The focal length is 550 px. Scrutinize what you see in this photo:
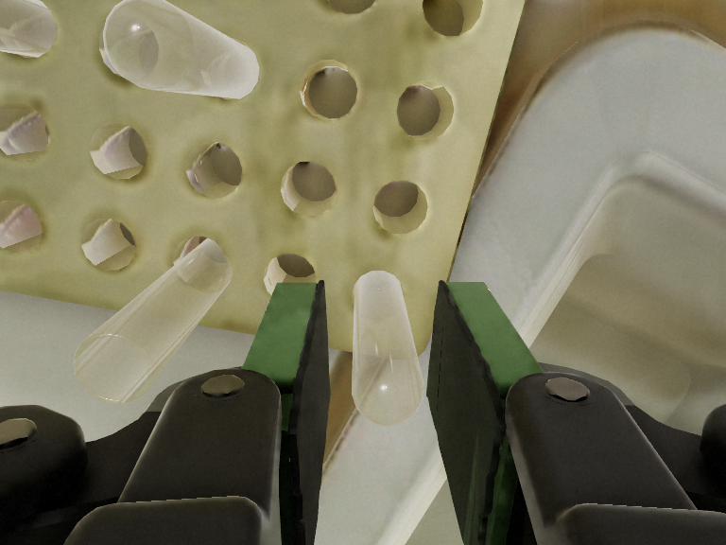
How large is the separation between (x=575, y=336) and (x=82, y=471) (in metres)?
0.42

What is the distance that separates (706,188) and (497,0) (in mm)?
81

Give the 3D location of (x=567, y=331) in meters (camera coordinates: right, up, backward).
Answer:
(0.160, -0.046, -0.428)

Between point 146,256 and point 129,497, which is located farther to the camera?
point 146,256

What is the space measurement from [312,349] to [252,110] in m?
0.06

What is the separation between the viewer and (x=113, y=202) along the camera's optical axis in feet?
0.40

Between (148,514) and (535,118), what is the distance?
5.24 inches

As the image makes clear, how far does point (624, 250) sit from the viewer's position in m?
0.23

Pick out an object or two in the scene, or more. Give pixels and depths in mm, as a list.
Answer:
- translucent tube [114,369]: 87 mm
- clear tube [391,403]: 80 mm

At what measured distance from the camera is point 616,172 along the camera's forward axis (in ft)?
0.49

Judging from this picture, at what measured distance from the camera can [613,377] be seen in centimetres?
44.0

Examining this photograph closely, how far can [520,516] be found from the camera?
6.8cm

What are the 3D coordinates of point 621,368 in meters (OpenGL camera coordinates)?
(0.206, -0.077, -0.437)

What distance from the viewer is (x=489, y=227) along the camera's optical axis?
149mm

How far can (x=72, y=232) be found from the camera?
12.4 cm

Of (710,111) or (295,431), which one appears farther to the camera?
(710,111)

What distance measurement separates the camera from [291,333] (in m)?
0.08

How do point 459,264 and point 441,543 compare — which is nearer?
point 459,264
